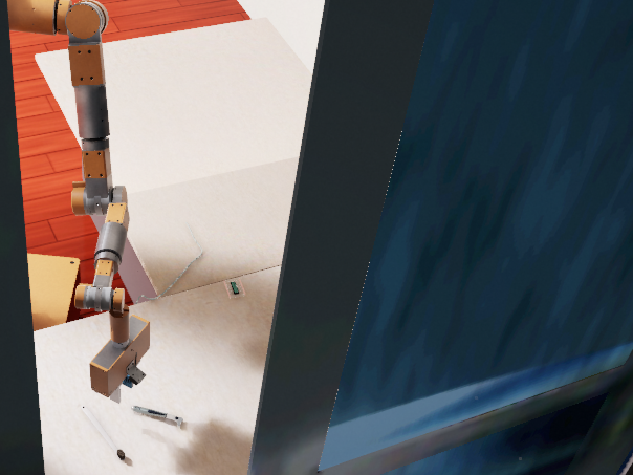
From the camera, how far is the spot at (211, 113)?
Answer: approximately 3.10 metres
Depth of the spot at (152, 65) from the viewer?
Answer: approximately 3.24 metres
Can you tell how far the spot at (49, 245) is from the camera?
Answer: approximately 3.49 metres
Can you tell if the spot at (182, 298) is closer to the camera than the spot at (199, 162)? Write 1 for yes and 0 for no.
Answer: 1
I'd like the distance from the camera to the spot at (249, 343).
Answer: approximately 2.47 metres
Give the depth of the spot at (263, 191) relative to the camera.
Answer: approximately 2.88 metres
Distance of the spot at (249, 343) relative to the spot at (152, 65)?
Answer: approximately 1.15 metres
